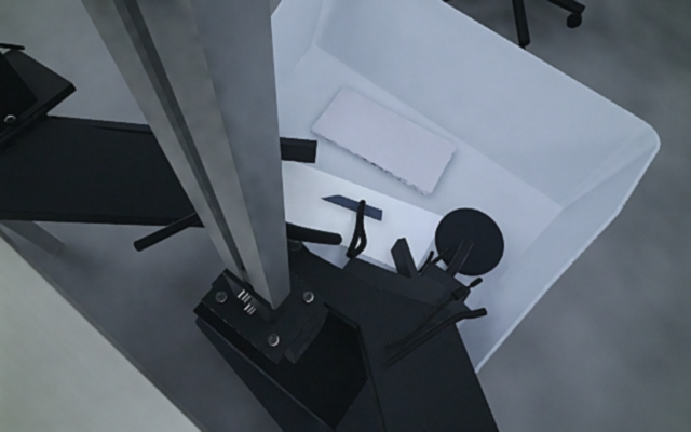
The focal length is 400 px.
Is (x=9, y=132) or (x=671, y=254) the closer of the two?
(x=9, y=132)

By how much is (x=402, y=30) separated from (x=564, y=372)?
1.04 meters

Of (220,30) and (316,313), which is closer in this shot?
(220,30)

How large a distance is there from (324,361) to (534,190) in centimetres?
35.5

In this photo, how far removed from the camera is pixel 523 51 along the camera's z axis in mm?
440

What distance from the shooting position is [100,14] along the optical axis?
8.2 centimetres

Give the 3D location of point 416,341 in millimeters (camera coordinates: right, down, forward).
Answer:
(53, 95, 304)

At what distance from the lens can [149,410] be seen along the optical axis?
0.29 m

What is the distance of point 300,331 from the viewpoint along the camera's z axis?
0.30 metres

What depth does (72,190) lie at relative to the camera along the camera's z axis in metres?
0.34

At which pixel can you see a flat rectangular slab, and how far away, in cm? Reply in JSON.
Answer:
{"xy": [385, 127], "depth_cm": 45.6}

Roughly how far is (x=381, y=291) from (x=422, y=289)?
40mm

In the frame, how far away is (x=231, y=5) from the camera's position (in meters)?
0.07

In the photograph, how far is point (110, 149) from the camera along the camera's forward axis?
35.6 cm

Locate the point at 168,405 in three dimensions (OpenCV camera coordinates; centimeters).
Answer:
(-13.0, 14.0, 29.7)

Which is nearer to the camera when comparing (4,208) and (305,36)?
(4,208)

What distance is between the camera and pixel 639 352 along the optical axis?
3.755ft

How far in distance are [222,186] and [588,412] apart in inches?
50.06

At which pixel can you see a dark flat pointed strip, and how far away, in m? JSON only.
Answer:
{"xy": [332, 199], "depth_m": 0.411}
